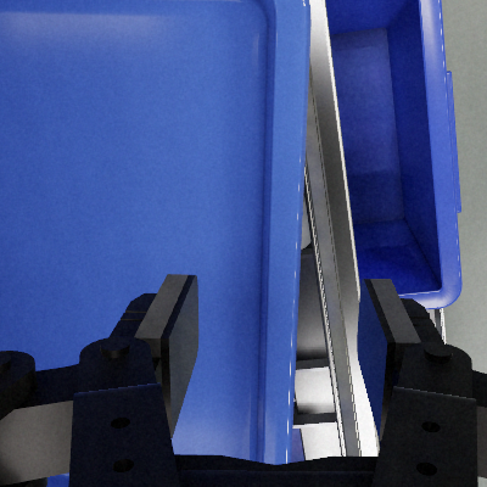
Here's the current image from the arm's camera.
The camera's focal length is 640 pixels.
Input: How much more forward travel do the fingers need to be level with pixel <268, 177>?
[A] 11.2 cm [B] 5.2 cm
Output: A
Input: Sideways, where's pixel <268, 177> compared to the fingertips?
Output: 0.5 cm left
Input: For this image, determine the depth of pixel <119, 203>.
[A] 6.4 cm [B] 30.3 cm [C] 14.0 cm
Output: B
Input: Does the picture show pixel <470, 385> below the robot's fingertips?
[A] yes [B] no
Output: A
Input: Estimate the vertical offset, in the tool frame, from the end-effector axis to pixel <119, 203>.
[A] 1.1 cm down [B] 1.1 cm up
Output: A
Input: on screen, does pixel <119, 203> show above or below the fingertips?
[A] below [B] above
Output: B
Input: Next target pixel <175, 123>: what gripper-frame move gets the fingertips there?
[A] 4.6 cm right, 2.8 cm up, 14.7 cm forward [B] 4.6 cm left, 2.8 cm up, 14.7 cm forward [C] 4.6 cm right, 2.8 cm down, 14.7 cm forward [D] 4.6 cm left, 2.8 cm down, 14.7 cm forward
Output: B
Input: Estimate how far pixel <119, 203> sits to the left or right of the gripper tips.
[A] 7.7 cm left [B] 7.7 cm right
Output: A
